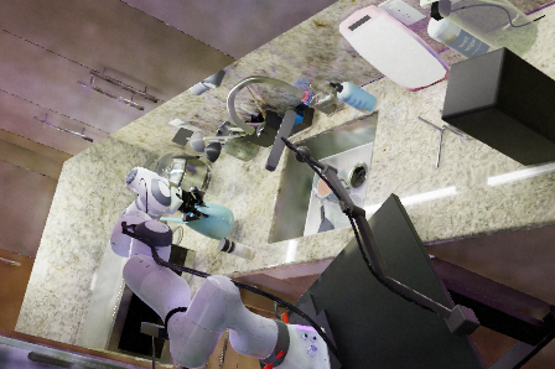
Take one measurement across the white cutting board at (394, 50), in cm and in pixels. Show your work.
True size: about 31.9 cm
Edges: (351, 14), (435, 84)
Size in the image = sqrt((435 - 351)^2 + (84 - 14)^2) = 109 px
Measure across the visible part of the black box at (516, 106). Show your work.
True size: about 20.6 cm
Edges: (494, 148), (538, 69)
Size in the image = sqrt((538 - 494)^2 + (148 - 69)^2) = 90 px
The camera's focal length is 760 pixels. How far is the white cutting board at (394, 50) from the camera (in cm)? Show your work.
Distance from the camera = focal length * true size / size in the image = 760 * 31.9 / 109 = 222.4 cm
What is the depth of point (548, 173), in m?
1.773
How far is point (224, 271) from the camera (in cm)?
287.1
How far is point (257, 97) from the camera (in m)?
2.749
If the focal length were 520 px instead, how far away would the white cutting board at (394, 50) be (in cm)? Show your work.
Distance from the camera = focal length * true size / size in the image = 520 * 31.9 / 109 = 152.2 cm
